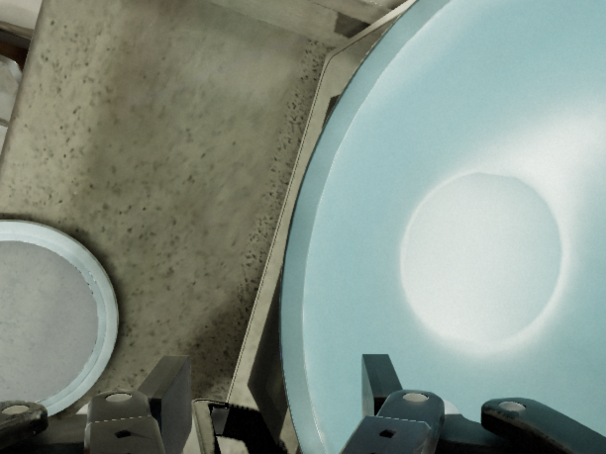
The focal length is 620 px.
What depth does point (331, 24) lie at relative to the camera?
55.0 centimetres

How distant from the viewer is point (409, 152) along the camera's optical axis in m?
0.330

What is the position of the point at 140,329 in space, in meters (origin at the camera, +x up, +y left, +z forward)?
(-0.099, 0.157, 0.595)

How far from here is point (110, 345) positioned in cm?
57.6

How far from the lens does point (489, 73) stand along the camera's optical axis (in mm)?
316

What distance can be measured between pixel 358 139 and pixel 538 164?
0.136m

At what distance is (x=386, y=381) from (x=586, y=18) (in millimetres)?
229

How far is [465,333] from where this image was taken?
36.3cm

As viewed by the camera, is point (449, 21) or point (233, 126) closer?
point (449, 21)

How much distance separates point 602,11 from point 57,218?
469 mm

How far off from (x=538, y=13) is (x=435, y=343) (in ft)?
0.604

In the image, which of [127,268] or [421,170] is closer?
[421,170]

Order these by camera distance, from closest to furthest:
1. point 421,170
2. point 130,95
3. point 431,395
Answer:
point 431,395, point 421,170, point 130,95

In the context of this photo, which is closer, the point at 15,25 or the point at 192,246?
the point at 192,246

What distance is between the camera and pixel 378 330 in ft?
1.104

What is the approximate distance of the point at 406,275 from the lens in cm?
35.1

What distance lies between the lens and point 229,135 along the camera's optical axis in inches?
23.62

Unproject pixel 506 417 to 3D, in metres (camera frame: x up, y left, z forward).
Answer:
(-0.036, -0.038, 0.116)

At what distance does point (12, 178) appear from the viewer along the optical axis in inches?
21.87

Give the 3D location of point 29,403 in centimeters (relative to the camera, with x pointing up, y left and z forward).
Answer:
(-3.6, 5.6, 12.6)

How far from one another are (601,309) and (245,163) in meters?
0.351

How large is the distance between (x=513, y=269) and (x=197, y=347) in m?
0.347

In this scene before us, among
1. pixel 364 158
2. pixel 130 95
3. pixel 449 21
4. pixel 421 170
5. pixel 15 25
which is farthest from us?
pixel 15 25
